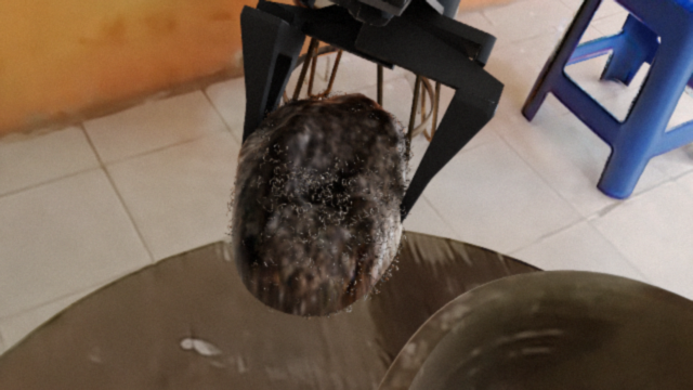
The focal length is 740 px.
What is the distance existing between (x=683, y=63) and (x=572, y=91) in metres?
0.292

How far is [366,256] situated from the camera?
1.108 feet

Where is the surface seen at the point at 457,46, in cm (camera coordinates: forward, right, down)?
(33.5, 5.0, -6.7)

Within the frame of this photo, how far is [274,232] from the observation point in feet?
1.063

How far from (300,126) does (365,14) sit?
78mm

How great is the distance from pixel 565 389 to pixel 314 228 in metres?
0.191

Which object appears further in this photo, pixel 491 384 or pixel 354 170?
pixel 491 384

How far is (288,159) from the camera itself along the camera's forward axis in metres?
0.333

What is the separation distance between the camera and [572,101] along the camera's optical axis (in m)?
1.777

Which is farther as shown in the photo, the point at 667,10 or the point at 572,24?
the point at 572,24

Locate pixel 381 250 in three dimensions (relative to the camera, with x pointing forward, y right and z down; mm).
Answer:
(341, 16, 26)

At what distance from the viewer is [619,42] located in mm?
1969

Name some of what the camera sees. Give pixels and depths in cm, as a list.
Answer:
- blue stool [672, 18]: 150.2 cm

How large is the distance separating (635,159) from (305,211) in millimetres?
1515

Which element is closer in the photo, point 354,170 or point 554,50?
point 354,170

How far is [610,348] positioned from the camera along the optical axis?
40.1cm

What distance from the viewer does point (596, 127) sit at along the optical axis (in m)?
1.734

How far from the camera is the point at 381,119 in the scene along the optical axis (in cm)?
35.9
